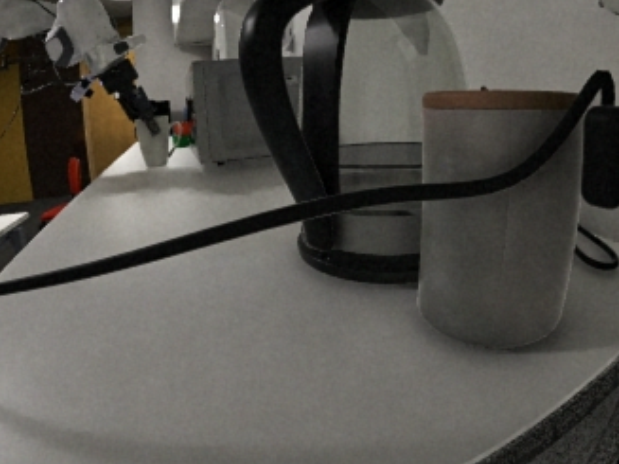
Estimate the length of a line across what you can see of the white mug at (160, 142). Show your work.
Physical size ≈ 10.3 cm
Endpoints: (157, 117), (164, 166)
Apparent size = √((164 - 157)² + (166 - 117)²) = 49 px
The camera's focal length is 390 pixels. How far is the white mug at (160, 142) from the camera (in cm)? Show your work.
Depth = focal length · physical size / apparent size = 390 · 10.3 / 49 = 82.0 cm
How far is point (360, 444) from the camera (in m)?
0.13
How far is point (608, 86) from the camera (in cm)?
11.4
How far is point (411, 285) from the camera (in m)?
0.27
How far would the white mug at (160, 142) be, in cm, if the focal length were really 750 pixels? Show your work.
Depth = focal length · physical size / apparent size = 750 · 10.3 / 49 = 157.7 cm
